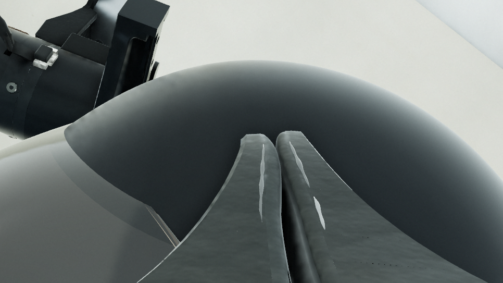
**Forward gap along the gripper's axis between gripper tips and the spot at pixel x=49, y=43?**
188 mm

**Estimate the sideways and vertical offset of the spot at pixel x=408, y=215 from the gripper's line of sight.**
right 34 mm and down 19 mm

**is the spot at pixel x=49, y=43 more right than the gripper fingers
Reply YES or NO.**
NO

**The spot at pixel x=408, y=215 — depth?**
131 mm

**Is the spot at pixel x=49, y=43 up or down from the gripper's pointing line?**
down

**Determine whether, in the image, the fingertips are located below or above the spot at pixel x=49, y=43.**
below

